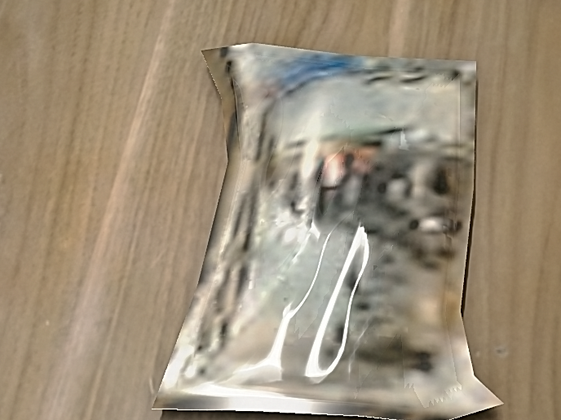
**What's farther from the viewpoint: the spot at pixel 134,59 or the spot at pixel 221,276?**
the spot at pixel 134,59

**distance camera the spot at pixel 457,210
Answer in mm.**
414 millimetres

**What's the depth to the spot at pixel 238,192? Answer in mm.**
423 millimetres

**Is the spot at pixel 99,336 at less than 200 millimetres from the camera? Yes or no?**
no

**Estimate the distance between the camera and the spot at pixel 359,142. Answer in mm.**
424 millimetres

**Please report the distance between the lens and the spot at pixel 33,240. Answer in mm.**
428 millimetres

